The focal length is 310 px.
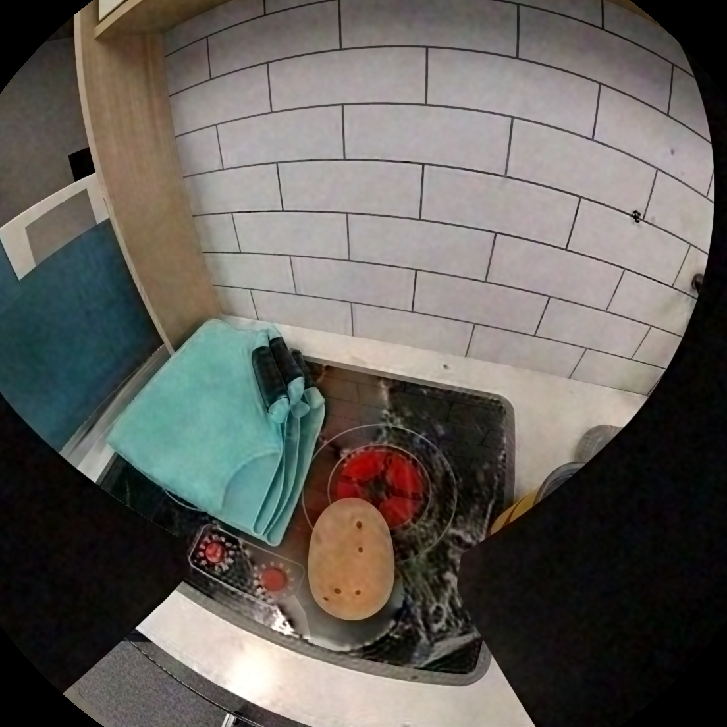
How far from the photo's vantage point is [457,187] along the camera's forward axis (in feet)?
0.522

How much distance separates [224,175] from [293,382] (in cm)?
16.7

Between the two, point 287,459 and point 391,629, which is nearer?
point 391,629

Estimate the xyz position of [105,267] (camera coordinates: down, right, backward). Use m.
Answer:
(-0.090, -0.243, -0.210)

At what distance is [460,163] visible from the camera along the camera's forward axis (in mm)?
148

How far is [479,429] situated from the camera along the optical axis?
19.6cm

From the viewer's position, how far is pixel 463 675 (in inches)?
3.55

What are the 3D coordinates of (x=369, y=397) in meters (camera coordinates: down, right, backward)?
(0.024, 0.004, -0.218)

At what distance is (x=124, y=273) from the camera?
0.769 ft

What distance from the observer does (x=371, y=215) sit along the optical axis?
0.189m

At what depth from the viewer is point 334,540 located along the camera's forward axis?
121mm

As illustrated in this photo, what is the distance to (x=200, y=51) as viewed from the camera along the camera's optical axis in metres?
0.114

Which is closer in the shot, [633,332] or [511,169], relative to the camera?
[511,169]

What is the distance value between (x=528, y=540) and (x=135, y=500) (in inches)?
8.73

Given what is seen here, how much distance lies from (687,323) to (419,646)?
29.3 centimetres

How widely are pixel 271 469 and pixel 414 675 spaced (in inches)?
5.39
